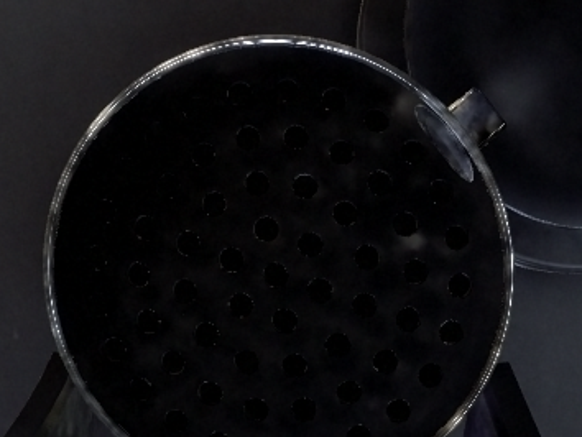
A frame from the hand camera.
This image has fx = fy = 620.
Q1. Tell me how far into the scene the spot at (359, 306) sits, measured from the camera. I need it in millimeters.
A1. 120 mm

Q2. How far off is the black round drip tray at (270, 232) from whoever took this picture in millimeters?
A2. 120 mm

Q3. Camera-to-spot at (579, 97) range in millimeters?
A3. 83 mm

